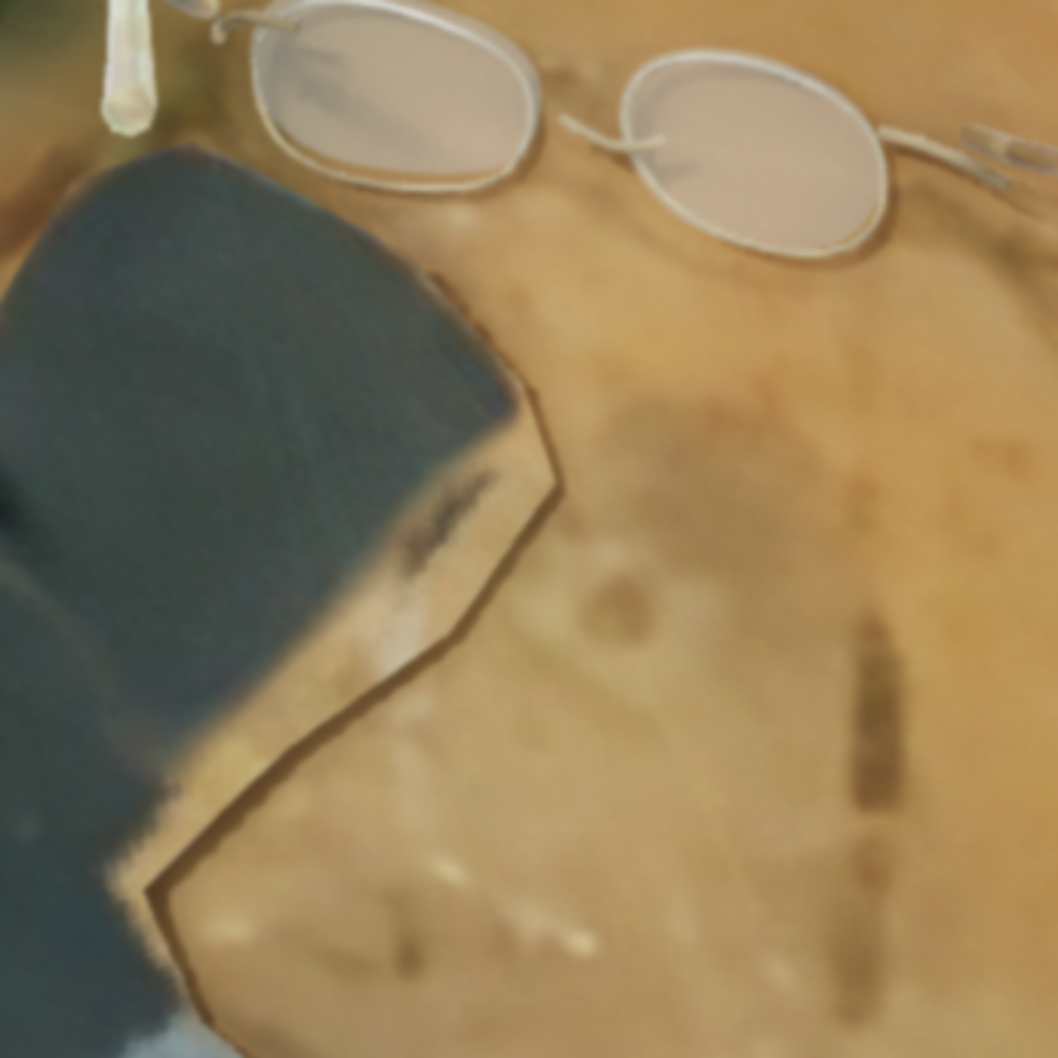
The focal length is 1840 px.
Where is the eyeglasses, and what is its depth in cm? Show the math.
Pixel: (352, 75)
Endpoints: (212, 33), (531, 140)
Apparent size = sqrt((531 - 212)^2 + (140 - 33)^2) = 336 px
Physical size: about 6.2 cm
Distance from the camera = focal length * physical size / apparent size = 1840 * 6.2 / 336 = 34.0 cm
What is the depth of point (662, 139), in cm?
35.4
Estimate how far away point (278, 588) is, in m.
0.32
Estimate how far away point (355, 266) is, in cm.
33.6
